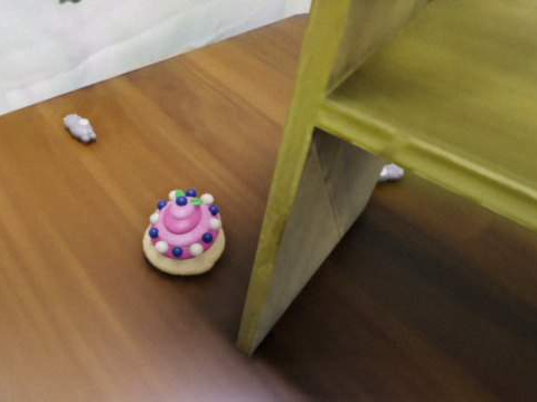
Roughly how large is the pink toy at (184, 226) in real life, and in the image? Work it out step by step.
Physical span ≈ 4.9 cm
Edges: (184, 193), (184, 274)
Span in pixels = 274 − 193 = 81 px
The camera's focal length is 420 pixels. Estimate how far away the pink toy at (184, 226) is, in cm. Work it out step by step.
Depth = focal length × physical span / span in pixels = 420 × 4.9 / 81 = 25.4 cm
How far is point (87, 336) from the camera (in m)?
0.236
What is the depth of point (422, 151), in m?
0.100
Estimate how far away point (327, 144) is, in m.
0.136
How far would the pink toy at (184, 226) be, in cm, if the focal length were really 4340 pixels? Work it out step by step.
Depth = focal length × physical span / span in pixels = 4340 × 4.9 / 81 = 262.5 cm
